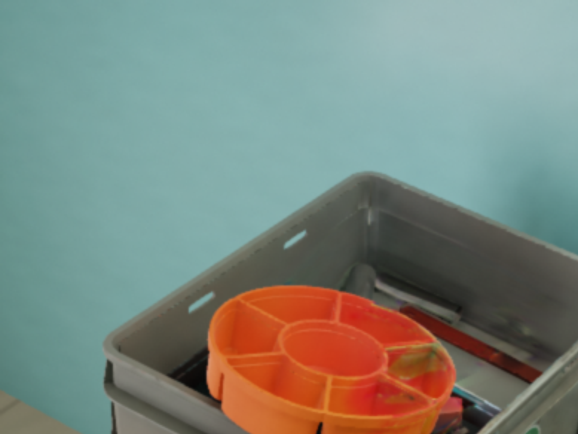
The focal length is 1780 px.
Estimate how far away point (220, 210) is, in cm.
247.7
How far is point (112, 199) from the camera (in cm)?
260.5
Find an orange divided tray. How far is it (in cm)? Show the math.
Location: (390, 369)
Edges: (208, 346), (447, 401)
Size in pixels = √((447 − 208)² + (401 − 346)²) = 245 px
Physical size ≈ 22.8 cm
Distance from the camera = focal length × physical size / size in pixels = 1780 × 22.8 / 245 = 165.6 cm
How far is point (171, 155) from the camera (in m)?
2.48
